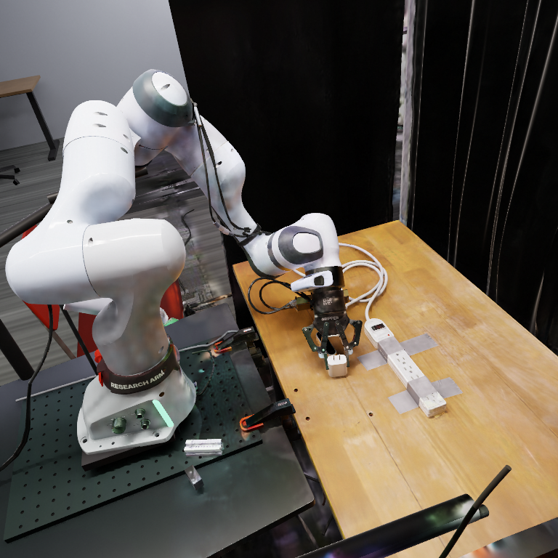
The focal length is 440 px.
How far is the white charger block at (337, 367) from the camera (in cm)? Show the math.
Actual span ≈ 4.8 cm
Edges: (336, 355), (338, 376)
Span in pixels = √((338 - 336)² + (376 - 355)²) = 21 px
Depth = focal length · actual span / span in pixels = 440 · 4.8 / 21 = 100.6 cm
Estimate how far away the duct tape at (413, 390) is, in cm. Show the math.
Actual span ≈ 15.0 cm
Edges: (390, 402), (453, 380)
Span in pixels = √((453 - 390)² + (402 - 380)²) = 67 px
Depth = focal length · actual span / span in pixels = 440 · 15.0 / 67 = 98.5 cm
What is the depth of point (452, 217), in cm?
130.6
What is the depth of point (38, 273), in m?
0.612
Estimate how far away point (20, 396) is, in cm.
98.0
